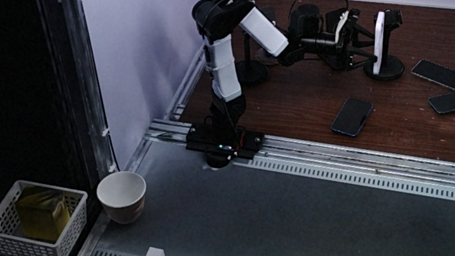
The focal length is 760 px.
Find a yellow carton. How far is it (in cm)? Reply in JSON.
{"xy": [51, 216], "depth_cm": 171.1}
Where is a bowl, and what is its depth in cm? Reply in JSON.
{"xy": [122, 186], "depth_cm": 181.9}
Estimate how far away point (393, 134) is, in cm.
194.9
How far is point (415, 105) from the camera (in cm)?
203.1
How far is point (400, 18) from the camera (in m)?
2.002
